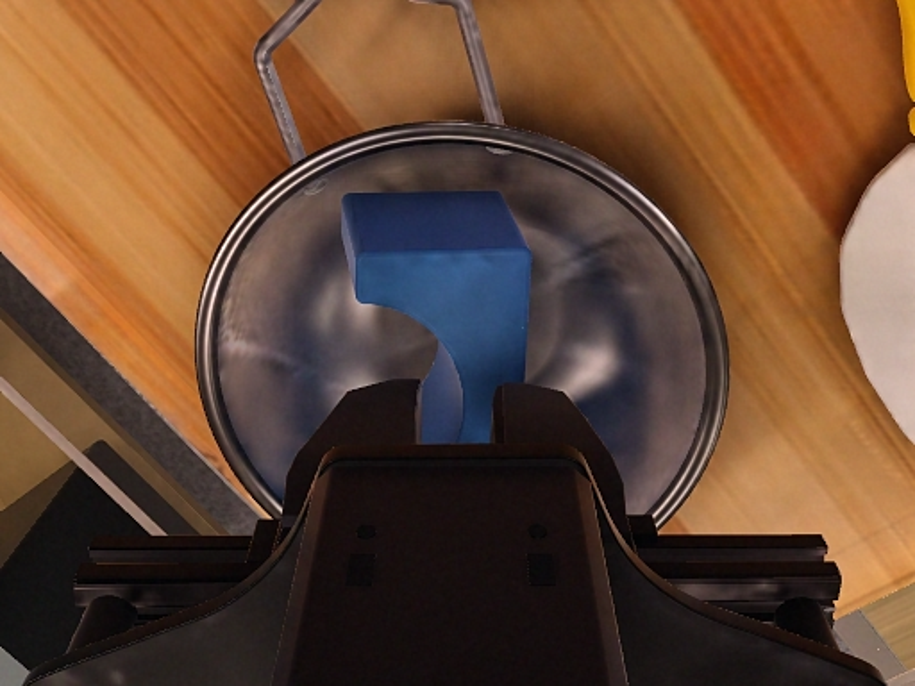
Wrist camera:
The spot at pixel column 229, row 399 lies ahead of the gripper tips, along the gripper axis, by 21 mm.
The gripper is lined up with the spot at pixel column 159, row 204 once it moves 60 mm to the left and 23 mm up.
Lining up the fingers on the spot at pixel column 667, row 72 means moving them 39 mm to the right and 52 mm up.
In the left-right direction, the spot at pixel column 229, row 399 is displaced from the claw by 43 mm to the left.
In the gripper's forward direction, the gap from the tips to the spot at pixel column 667, row 72 measures 40 mm.
